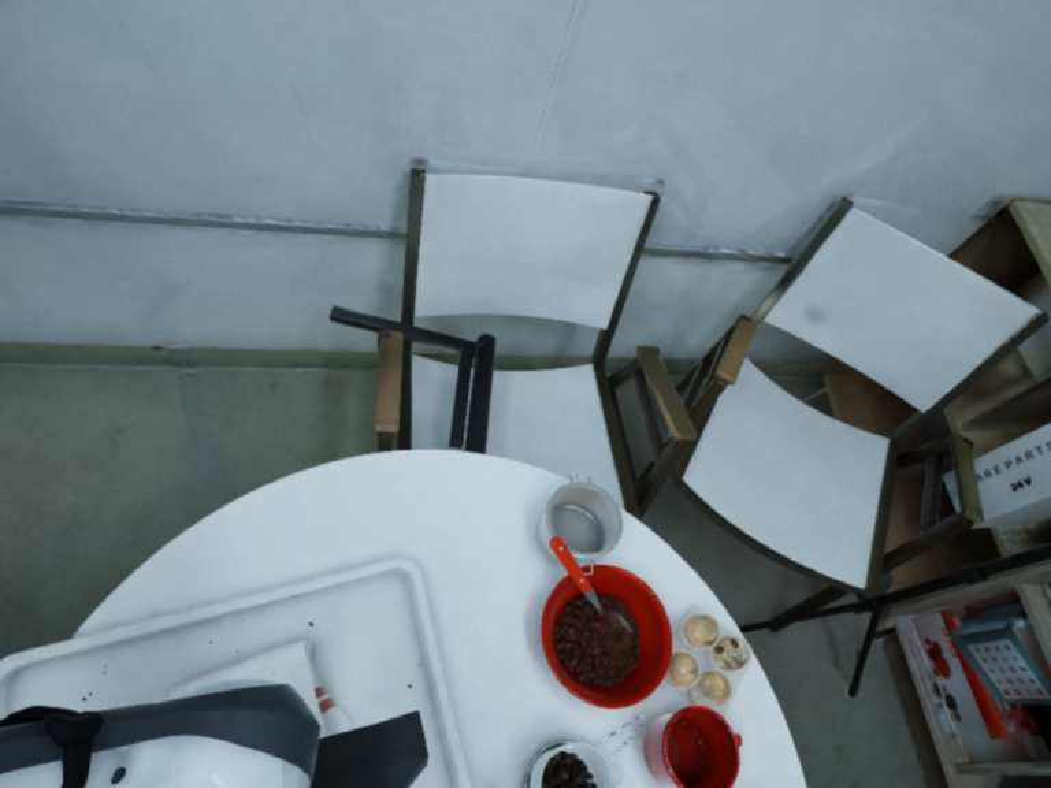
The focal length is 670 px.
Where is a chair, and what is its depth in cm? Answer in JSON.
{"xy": [563, 246], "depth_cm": 127.3}
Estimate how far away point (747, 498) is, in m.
1.379
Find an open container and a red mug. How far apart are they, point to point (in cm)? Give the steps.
Open container: pixel (587, 536), depth ~ 91.3 cm
Red mug: pixel (704, 735), depth ~ 81.2 cm
Difference across the image ~ 25.5 cm
Depth difference = 91.3 - 81.2 = 10.1 cm
Total distance = sqrt(difference across the image**2 + depth difference**2) = sqrt(25.5**2 + 10.1**2) = 27.4 cm
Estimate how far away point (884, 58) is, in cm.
106.3
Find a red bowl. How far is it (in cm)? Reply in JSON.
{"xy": [649, 657], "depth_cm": 82.8}
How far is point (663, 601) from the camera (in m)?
0.895
